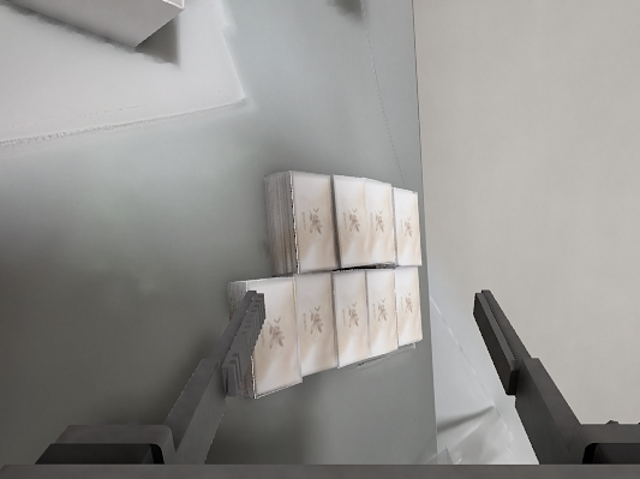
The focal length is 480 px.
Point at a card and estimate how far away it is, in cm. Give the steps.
Pixel: (323, 255)
Edges: (309, 173), (317, 271)
Span in pixels = √((317 - 309)² + (271 - 173)²) = 98 px
Real span ≈ 9.0 cm
Depth = focal length · real span / span in pixels = 480 · 9.0 / 98 = 44.1 cm
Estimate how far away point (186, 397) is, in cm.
13.8
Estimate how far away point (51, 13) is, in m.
0.298
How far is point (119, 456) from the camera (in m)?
0.106
